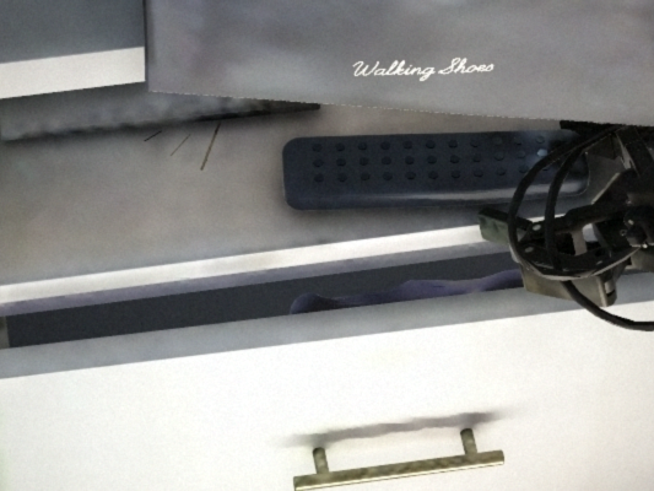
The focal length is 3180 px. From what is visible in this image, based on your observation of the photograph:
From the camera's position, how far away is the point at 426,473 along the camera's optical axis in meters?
2.011

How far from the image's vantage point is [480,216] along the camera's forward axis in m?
1.910

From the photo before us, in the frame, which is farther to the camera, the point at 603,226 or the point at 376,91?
the point at 603,226

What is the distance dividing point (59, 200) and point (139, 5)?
0.201m

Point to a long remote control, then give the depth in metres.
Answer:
(459, 179), 1.928 metres

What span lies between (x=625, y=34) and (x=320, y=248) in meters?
0.323

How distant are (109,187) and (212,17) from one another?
29.1 cm

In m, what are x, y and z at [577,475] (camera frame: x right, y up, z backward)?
(0.165, -0.151, -2.091)

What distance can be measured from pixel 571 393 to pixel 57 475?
12.96 inches

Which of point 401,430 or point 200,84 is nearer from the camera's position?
point 200,84

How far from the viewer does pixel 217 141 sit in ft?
6.470

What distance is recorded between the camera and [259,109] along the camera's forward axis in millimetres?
1979

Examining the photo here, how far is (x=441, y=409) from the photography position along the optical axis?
201.0cm

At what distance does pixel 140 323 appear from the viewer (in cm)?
223.3

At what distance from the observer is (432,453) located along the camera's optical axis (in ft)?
6.710

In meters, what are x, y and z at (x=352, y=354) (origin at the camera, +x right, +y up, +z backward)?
(0.016, -0.067, -1.951)

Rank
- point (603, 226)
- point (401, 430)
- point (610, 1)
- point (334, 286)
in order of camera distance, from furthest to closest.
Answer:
point (334, 286), point (401, 430), point (603, 226), point (610, 1)

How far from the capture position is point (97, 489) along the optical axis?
6.610 feet
